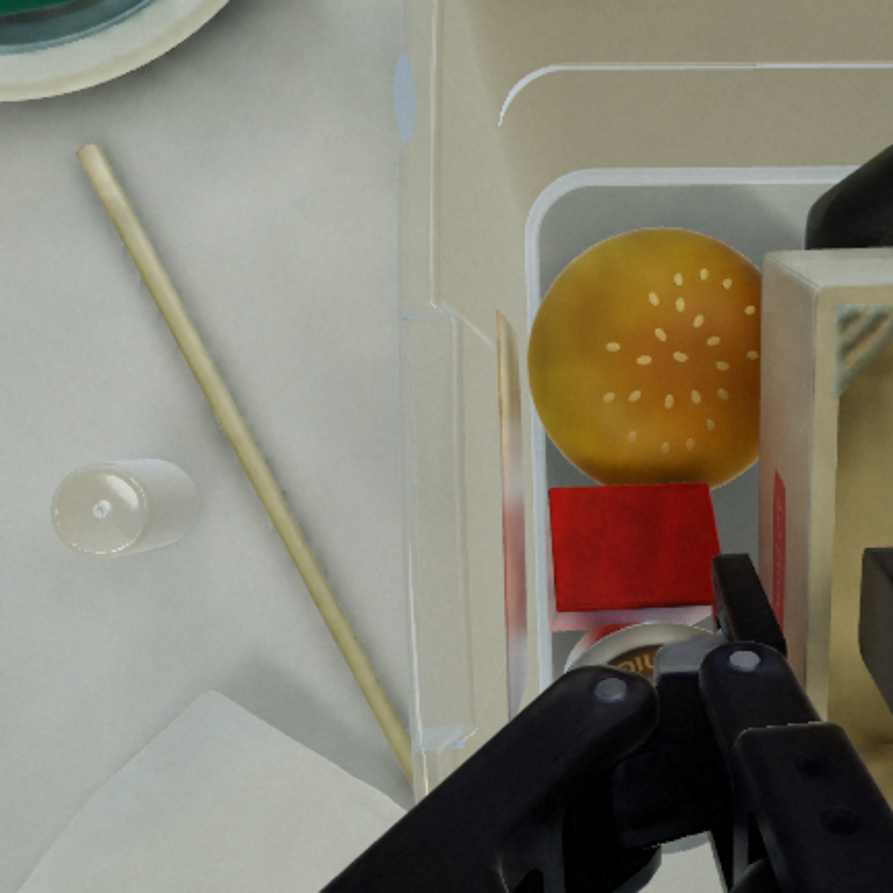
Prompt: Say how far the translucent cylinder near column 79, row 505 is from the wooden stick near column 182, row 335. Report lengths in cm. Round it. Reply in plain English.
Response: Straight-line distance, the translucent cylinder near column 79, row 505 to the wooden stick near column 182, row 335: 5 centimeters.

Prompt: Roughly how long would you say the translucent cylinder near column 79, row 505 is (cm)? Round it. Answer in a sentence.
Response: End to end, the translucent cylinder near column 79, row 505 spans about 4 centimeters.

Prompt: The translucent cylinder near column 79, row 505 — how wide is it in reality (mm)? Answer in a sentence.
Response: The true width of the translucent cylinder near column 79, row 505 is 21 millimeters.

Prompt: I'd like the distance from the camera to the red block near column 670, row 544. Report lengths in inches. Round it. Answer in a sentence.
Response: The z-distance from the camera to the red block near column 670, row 544 is 9 inches.

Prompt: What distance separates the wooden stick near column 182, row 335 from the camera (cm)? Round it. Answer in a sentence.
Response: Along the camera's viewing axis, the wooden stick near column 182, row 335 is 24 centimeters out.

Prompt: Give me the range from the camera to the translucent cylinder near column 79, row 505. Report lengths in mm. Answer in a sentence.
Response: The translucent cylinder near column 79, row 505 is at a depth of 206 millimeters.

